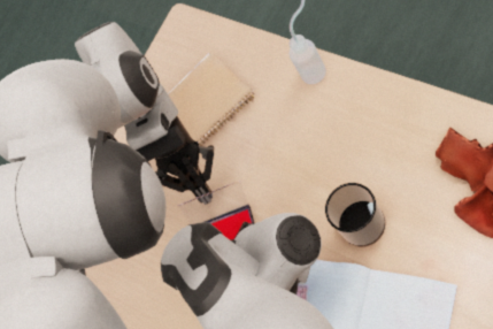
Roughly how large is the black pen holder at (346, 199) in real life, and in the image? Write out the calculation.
Physical size ~ 12.0 cm
Edges: (334, 189), (379, 238)
Size in pixels = sqrt((379 - 334)**2 + (238 - 189)**2) = 67 px
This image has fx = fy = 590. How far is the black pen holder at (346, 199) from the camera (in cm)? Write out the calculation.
Depth = focal length * physical size / size in pixels = 590 * 12.0 / 67 = 105.7 cm
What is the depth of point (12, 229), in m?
0.497
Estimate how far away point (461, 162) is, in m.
1.015
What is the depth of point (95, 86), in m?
0.613
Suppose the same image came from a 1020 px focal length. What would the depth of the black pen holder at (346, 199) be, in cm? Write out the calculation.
Depth = focal length * physical size / size in pixels = 1020 * 12.0 / 67 = 182.7 cm
